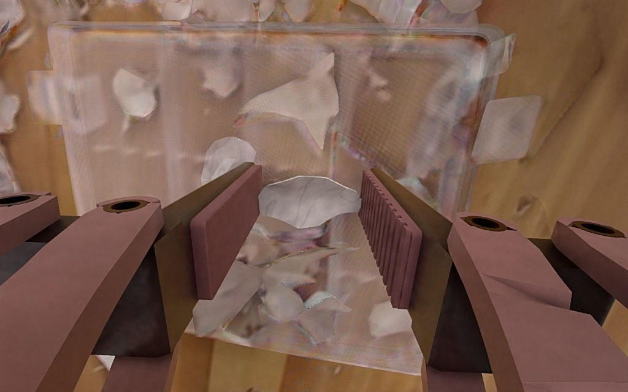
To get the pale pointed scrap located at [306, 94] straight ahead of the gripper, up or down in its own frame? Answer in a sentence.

For pointing at the pale pointed scrap located at [306, 94], the required vertical shift in the gripper's frame is up.

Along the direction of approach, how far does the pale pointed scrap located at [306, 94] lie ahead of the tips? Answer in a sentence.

In the gripper's forward direction, the gap from the tips to the pale pointed scrap located at [306, 94] measures 0.014 metres.

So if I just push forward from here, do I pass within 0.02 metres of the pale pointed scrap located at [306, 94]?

no

